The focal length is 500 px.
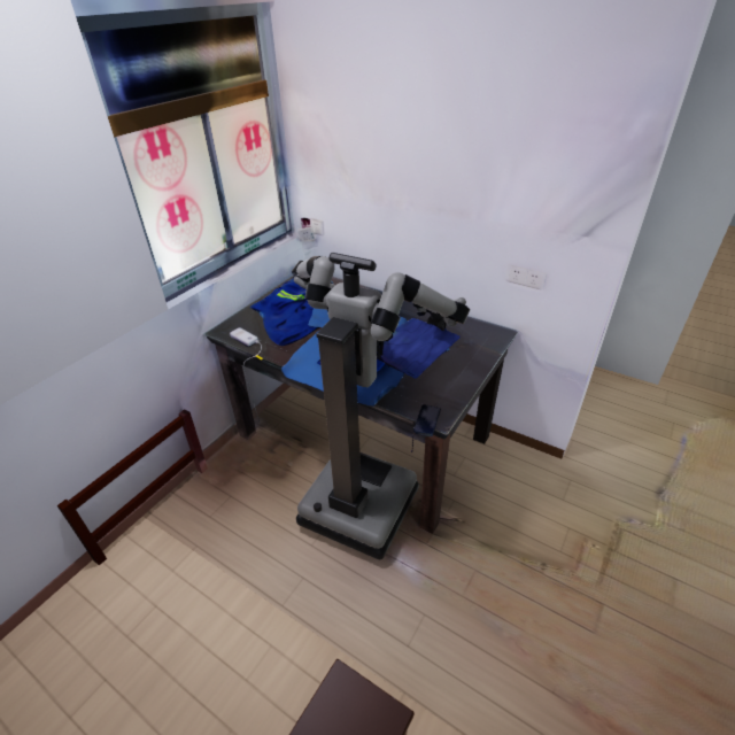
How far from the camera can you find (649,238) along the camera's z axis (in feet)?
9.57

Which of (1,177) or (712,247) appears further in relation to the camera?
(712,247)

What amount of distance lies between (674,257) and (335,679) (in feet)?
9.28

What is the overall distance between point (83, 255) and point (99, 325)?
0.30 meters

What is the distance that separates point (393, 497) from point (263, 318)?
1.16 meters

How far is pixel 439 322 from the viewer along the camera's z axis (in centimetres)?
225.2

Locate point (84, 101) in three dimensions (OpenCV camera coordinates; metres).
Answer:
(-1.013, -0.952, 1.776)

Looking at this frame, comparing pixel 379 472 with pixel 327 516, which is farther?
pixel 379 472

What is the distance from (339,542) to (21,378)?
1534mm

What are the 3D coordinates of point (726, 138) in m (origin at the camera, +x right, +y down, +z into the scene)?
(1.798, -1.148, 2.486)

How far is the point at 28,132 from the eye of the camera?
1660 mm

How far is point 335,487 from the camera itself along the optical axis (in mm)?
2325

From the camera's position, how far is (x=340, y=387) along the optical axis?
6.249 feet

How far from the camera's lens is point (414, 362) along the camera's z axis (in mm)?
2179

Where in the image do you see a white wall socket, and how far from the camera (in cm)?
[530, 280], 239.1 cm

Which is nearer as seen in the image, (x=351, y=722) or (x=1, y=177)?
(x=351, y=722)

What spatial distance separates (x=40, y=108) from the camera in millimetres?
1668

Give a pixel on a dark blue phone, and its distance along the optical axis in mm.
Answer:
(422,426), 2026 mm

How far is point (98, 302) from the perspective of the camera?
2066mm
